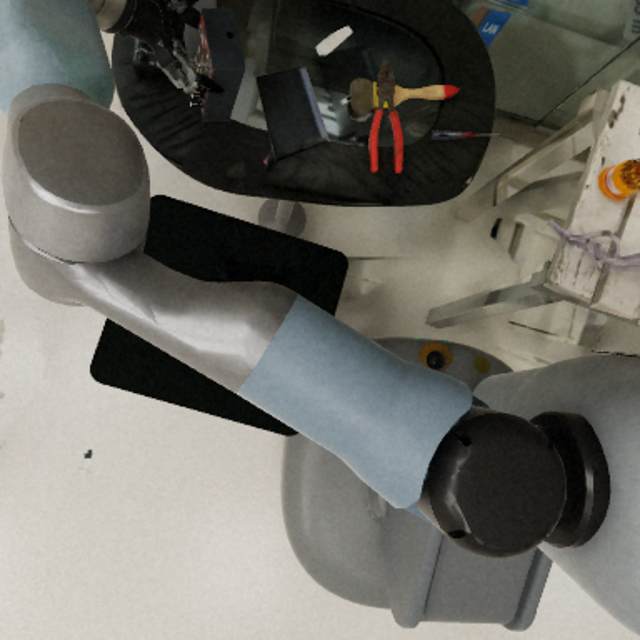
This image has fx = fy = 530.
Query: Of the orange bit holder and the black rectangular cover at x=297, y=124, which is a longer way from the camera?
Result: The black rectangular cover
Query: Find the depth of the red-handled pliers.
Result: Approximately 90.9 cm
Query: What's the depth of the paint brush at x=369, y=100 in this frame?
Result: Approximately 92.1 cm
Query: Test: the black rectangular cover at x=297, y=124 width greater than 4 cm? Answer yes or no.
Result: Yes
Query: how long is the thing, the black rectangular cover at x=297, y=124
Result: Approximately 14.4 cm
